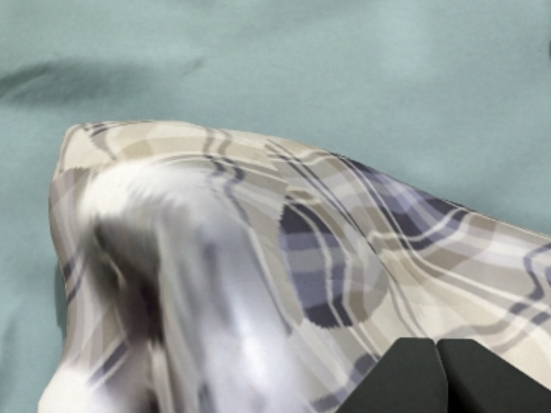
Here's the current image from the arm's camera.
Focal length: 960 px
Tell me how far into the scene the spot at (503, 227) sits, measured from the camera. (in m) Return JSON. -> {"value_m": 0.311}
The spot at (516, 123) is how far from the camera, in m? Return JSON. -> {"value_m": 0.360}
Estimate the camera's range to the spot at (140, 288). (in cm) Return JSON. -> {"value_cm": 23.4}
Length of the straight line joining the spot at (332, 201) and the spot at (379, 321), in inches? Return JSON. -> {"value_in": 1.6}
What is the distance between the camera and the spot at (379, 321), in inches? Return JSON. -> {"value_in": 9.5}
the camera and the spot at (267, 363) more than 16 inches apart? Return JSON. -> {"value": false}
